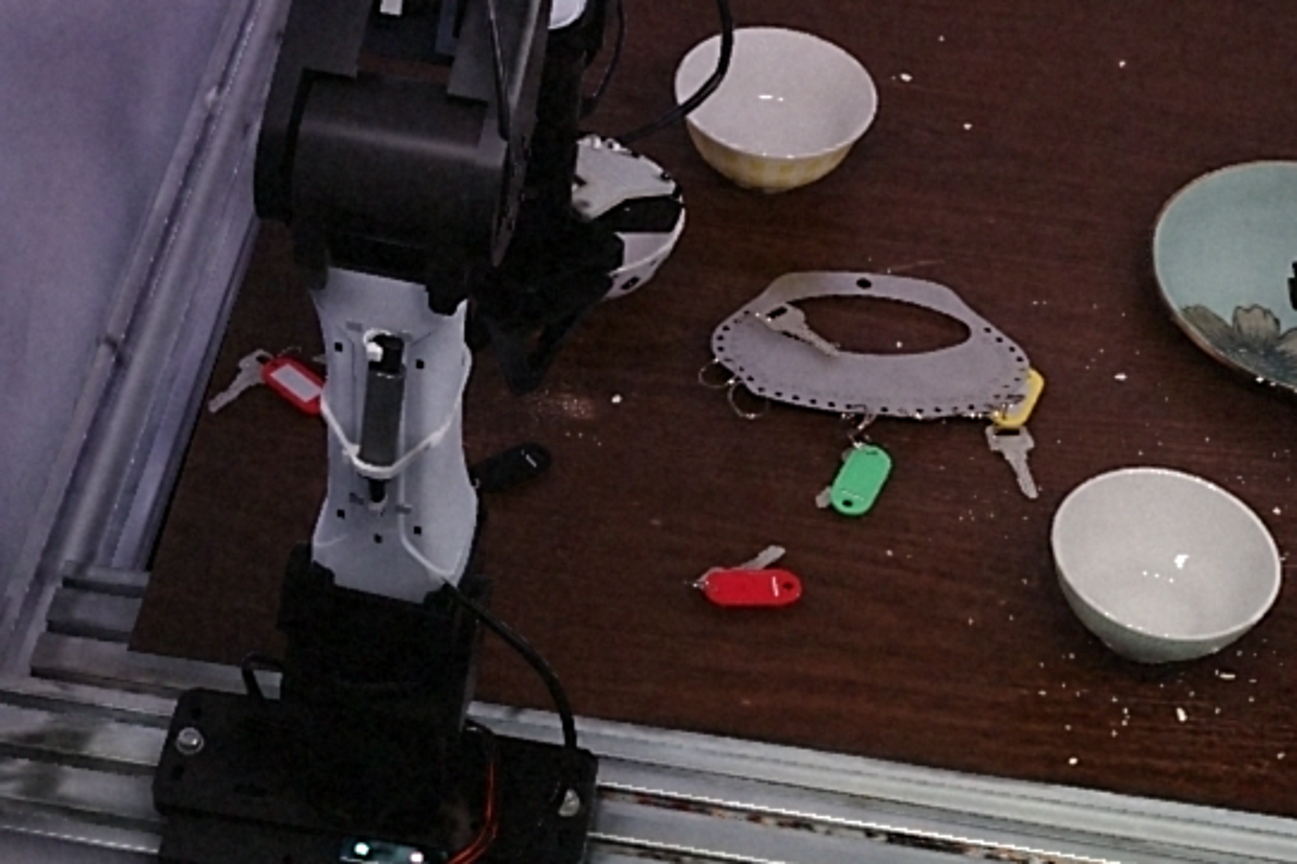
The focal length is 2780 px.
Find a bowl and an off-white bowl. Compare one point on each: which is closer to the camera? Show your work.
Bowl: pixel (817, 92), depth ≈ 164.7 cm
Off-white bowl: pixel (1214, 568), depth ≈ 139.4 cm
Comparison: 139.4 < 164.7
Closer: off-white bowl
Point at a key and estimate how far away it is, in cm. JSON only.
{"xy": [766, 587], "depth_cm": 140.2}
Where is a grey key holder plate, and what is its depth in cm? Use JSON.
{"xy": [853, 381], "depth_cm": 150.5}
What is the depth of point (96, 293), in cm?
157.3
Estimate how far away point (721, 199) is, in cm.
162.2
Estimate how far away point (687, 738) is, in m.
1.35
